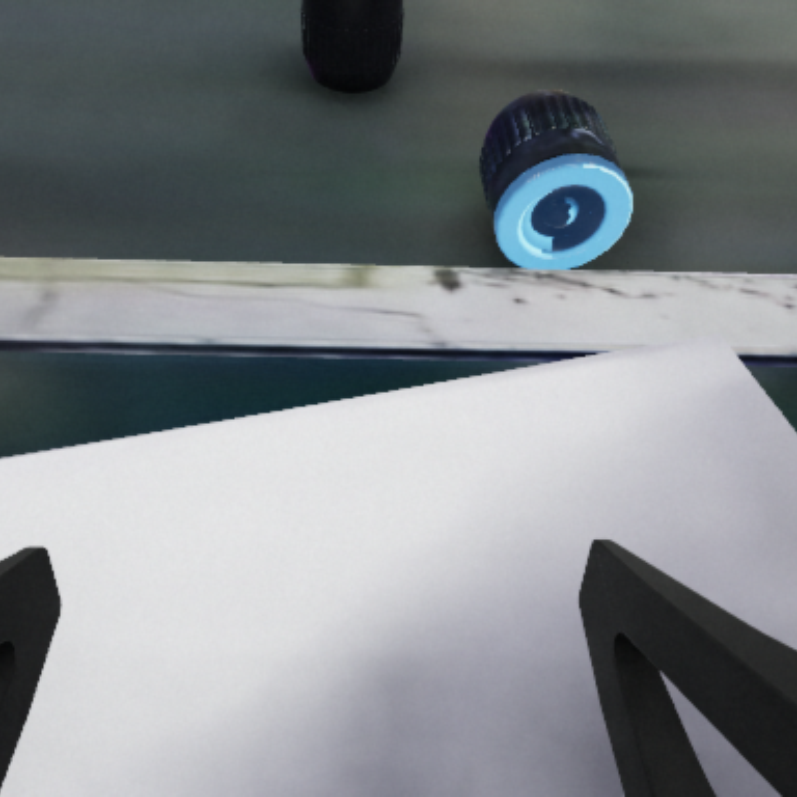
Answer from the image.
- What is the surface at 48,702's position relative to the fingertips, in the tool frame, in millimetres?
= left by 65, then down by 54, then forward by 16
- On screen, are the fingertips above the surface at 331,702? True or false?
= true
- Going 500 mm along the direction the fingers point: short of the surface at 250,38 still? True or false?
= false
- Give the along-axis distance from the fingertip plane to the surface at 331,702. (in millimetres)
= 17
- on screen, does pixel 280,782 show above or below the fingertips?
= below
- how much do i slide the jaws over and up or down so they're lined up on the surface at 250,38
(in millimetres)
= left by 66, then up by 84
